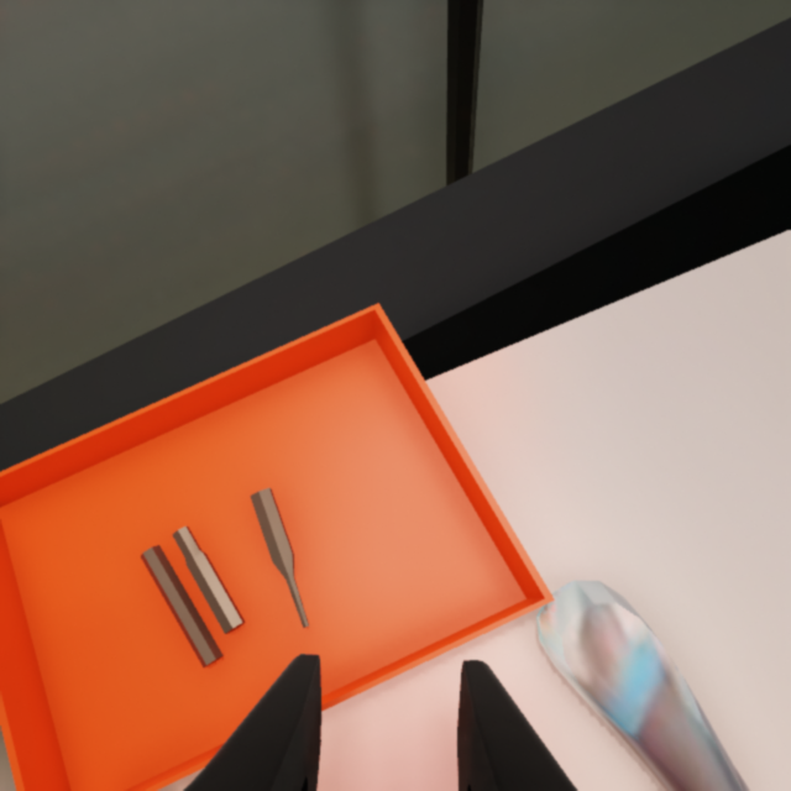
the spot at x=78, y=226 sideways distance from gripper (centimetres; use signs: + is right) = -16
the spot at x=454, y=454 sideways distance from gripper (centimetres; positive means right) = 1
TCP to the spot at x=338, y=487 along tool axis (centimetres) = 7
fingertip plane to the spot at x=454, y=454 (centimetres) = 6
